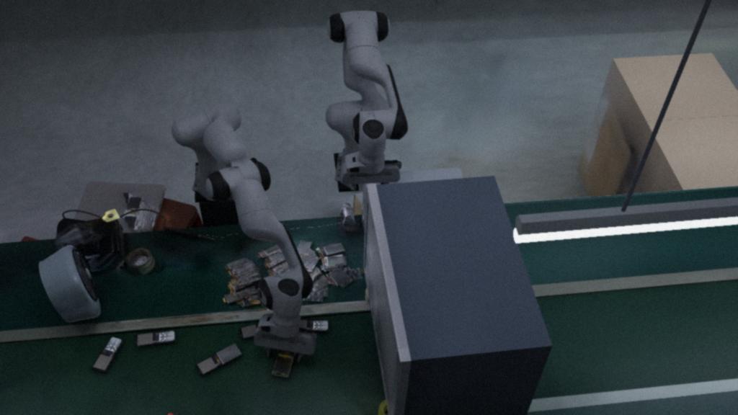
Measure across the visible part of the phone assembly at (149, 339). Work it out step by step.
Physical size: about 13.0 cm
Edge pixels: (135, 341), (175, 336)
Apparent size = sqrt((175 - 135)^2 + (341 - 336)^2) = 40 px
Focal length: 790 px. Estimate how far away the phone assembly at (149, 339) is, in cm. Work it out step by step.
Depth = focal length * physical size / apparent size = 790 * 13.0 / 40 = 256.8 cm
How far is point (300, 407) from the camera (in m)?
2.52
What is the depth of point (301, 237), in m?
2.98
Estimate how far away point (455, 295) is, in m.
2.25
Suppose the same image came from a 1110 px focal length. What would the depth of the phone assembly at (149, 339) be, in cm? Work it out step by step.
Depth = focal length * physical size / apparent size = 1110 * 13.0 / 40 = 360.8 cm
